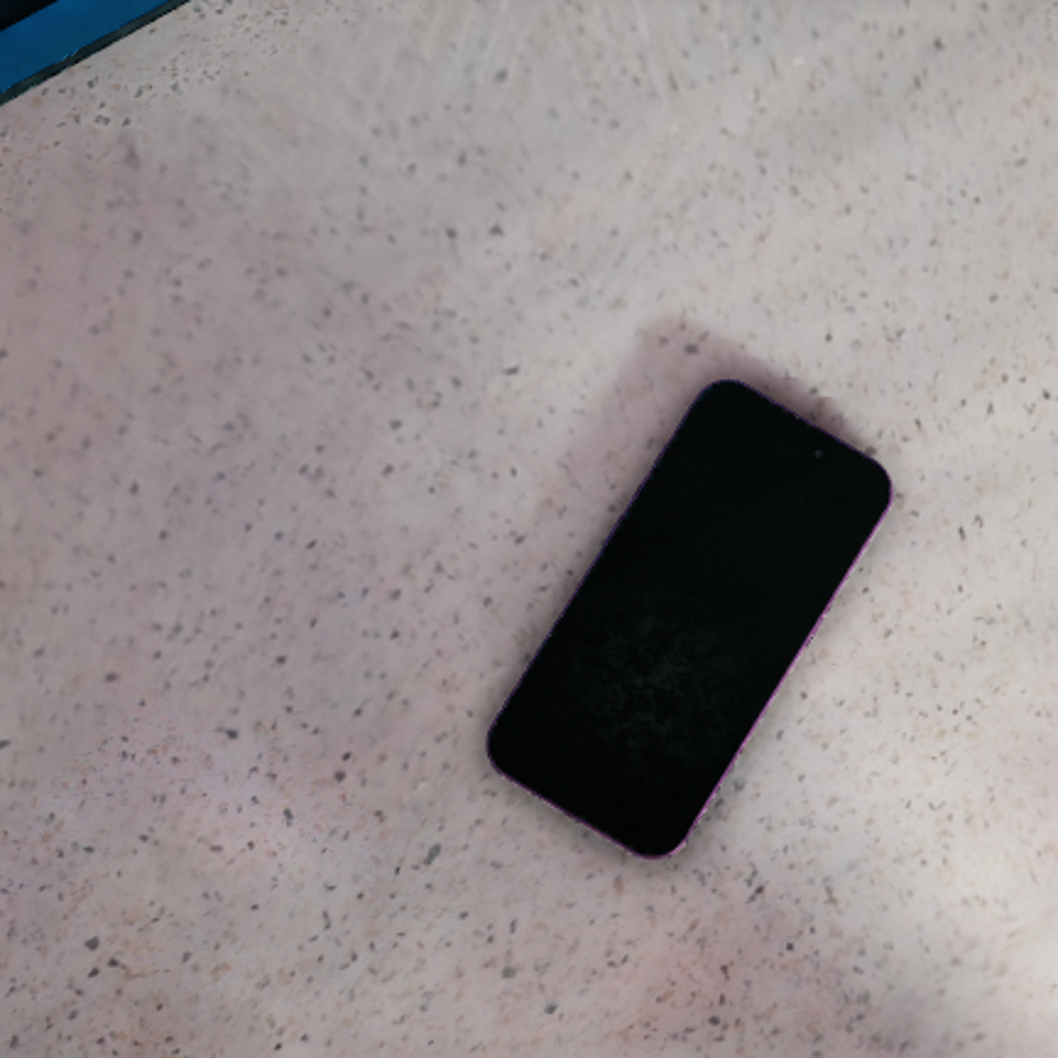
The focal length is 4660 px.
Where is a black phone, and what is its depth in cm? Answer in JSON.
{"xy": [650, 657], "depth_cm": 146.4}
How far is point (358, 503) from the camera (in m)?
1.480
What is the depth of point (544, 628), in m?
1.474
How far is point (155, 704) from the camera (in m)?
1.466
